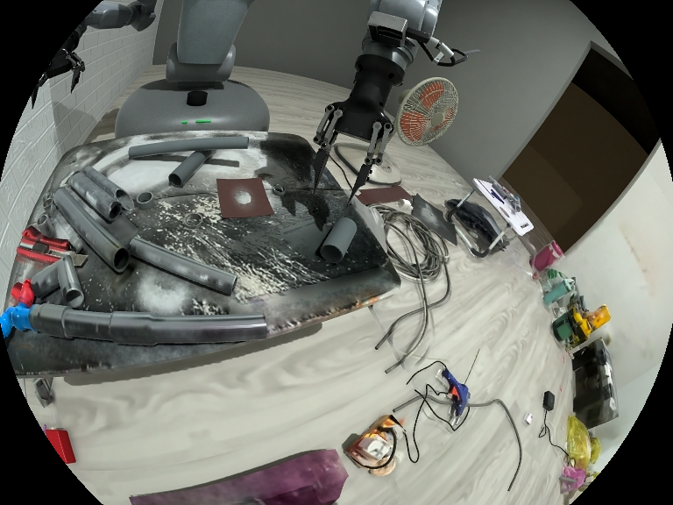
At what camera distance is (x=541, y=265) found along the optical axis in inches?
53.73

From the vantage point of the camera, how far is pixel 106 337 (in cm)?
13.5

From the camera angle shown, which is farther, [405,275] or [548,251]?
[548,251]

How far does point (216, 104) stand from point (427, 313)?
0.867 m

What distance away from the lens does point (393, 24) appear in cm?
16.5

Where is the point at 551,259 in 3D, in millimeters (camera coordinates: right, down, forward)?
(1646, 57, 1284)

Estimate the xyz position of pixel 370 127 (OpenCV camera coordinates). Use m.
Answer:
(0.042, -0.156, 0.265)

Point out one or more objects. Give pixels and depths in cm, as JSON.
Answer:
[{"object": "grey elbow fitting", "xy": [70, 281], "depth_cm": 13.3}, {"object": "short grey pipe", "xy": [334, 240], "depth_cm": 31.1}, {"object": "dark grey sheet", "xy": [435, 222], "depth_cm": 110.6}, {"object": "brown sandpaper", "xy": [226, 205], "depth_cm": 31.6}]

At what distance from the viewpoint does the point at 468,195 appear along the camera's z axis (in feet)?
3.592

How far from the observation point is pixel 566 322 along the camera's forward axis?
3.121ft

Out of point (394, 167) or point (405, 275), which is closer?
point (405, 275)

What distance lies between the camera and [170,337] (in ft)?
0.545

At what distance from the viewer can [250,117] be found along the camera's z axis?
57.6 cm

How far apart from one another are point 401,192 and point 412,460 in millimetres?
1116

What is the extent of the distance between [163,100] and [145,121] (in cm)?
11.2

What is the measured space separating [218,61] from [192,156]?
444 mm

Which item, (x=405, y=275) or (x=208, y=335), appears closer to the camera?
(x=208, y=335)

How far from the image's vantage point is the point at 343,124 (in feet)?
0.887
